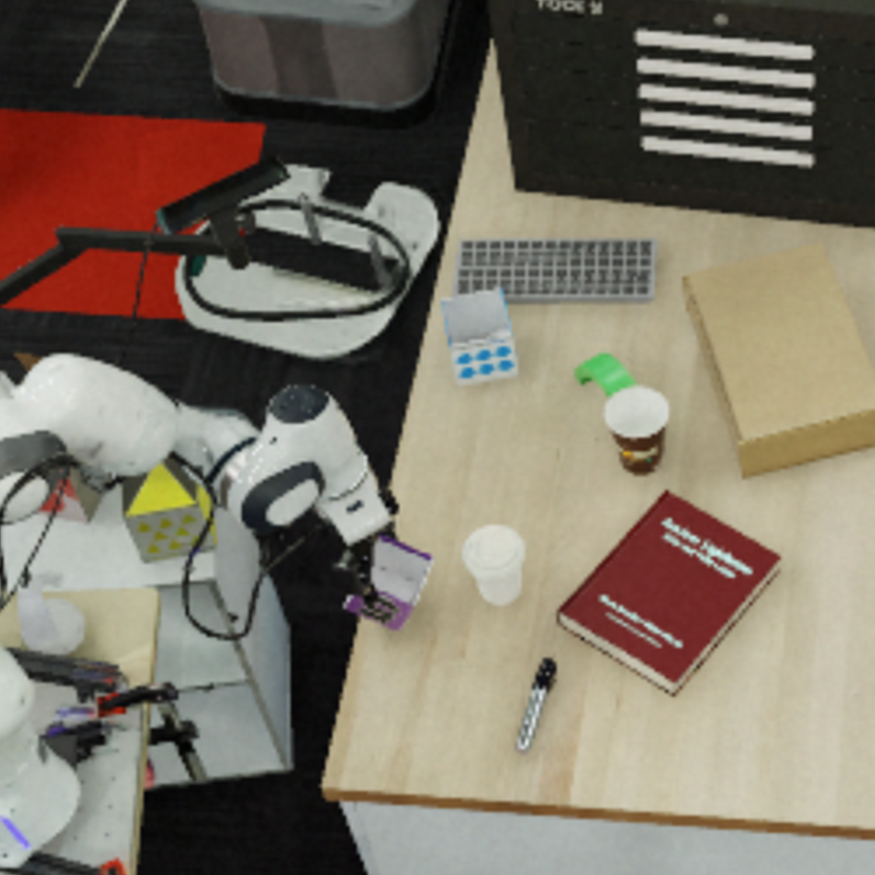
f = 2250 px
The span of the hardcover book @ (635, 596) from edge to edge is 24cm.
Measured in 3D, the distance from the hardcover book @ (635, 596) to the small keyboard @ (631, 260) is 61cm.
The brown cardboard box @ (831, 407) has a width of 22cm.
